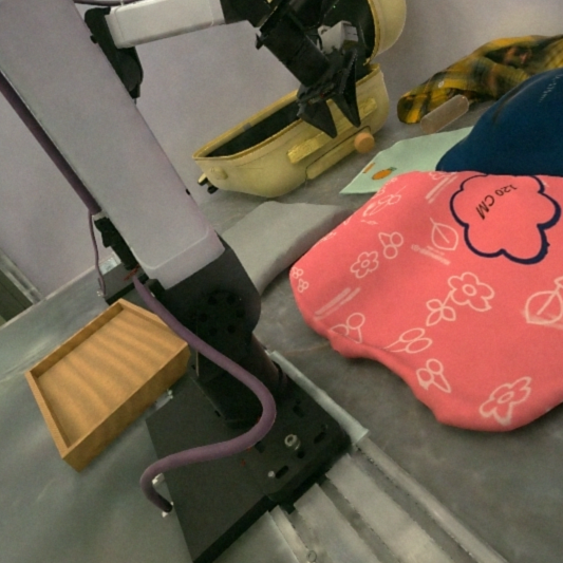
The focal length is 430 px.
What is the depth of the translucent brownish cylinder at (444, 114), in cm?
78.4
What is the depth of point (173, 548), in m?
0.310
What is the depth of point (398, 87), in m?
1.130
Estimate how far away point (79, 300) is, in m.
0.931
